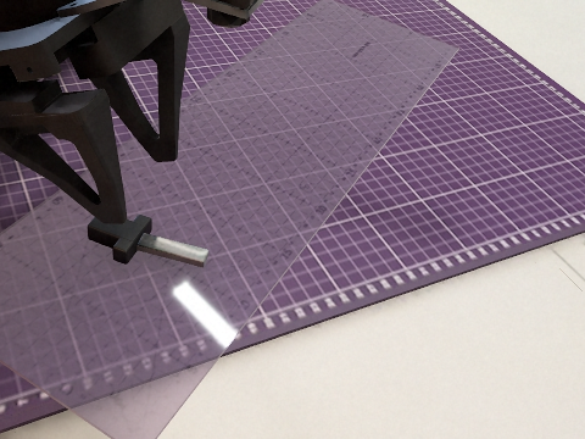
(1) Range to the point at (518, 338) in inches? No need to be exact. Say it as you would aloud.
Solution: fourteen inches
(2) depth check: the purple gridded cutting mat near (522, 187) vs the point at (107, 162), which is farther
Solution: the purple gridded cutting mat near (522, 187)
(3) From the camera, how far is the point at (522, 87) in inches? No need to be exact. Say it as you would aloud.
Solution: twenty-three inches
(4) Less than 10 inches between the lens and the point at (489, 172)?
Solution: no
